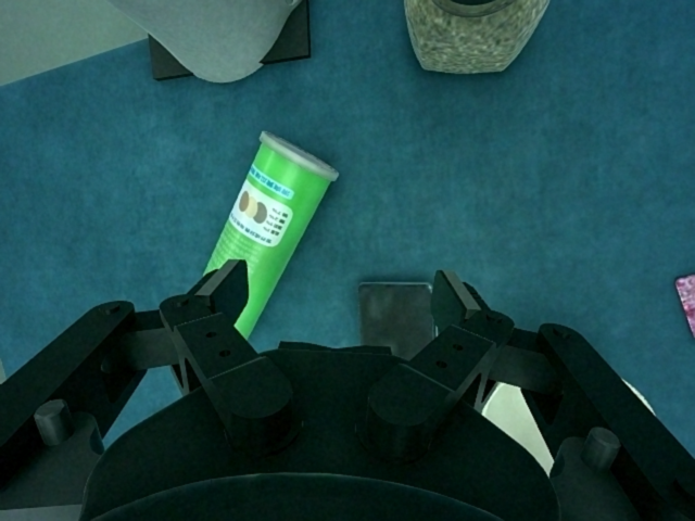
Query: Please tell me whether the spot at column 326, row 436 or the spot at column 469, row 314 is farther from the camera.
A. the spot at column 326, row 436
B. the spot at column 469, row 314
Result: B. the spot at column 469, row 314
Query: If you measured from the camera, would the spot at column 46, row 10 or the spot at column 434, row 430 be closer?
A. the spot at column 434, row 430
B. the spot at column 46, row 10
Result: A. the spot at column 434, row 430
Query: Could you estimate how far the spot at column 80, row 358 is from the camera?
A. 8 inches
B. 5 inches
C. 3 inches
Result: C. 3 inches
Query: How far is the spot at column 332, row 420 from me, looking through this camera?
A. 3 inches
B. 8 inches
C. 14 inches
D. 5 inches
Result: A. 3 inches
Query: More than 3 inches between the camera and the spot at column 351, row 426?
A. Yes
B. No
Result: B. No
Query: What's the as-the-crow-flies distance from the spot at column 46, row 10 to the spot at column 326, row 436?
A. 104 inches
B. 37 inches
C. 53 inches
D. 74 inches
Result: D. 74 inches
